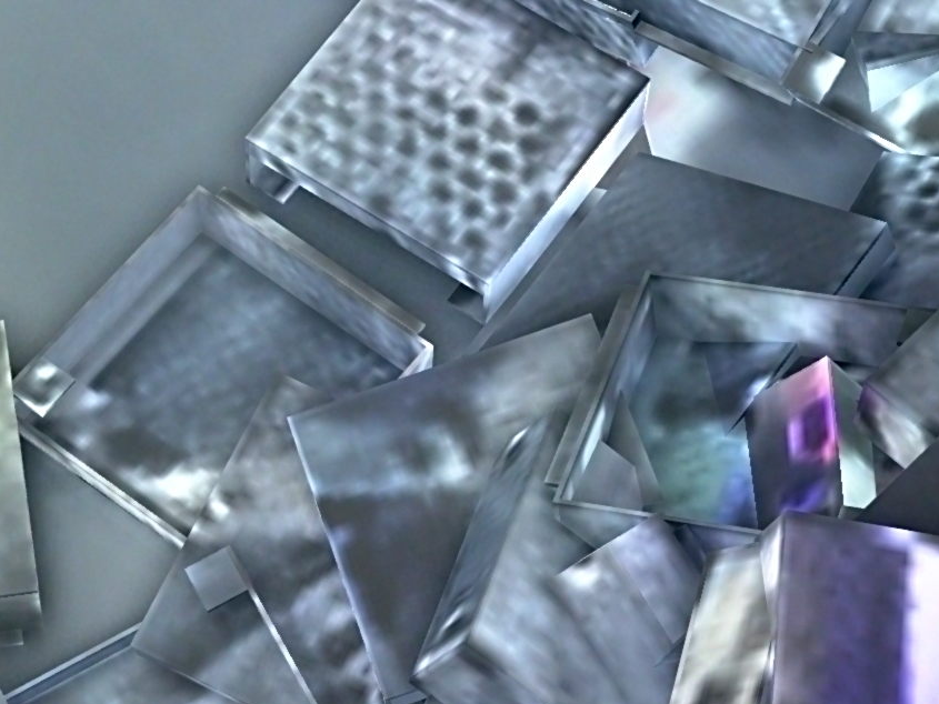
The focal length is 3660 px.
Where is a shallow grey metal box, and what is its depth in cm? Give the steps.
Pixel: (456, 128)
Edge pixels: (317, 51), (577, 208)
Apparent size = √((577 − 317)² + (208 − 51)²) = 304 px
True size ≈ 4.4 cm
Depth = focal length × true size ÷ apparent size = 3660 × 4.4 ÷ 304 = 53.0 cm
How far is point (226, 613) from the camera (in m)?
0.484
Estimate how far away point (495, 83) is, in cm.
52.8
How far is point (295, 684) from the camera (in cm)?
48.0
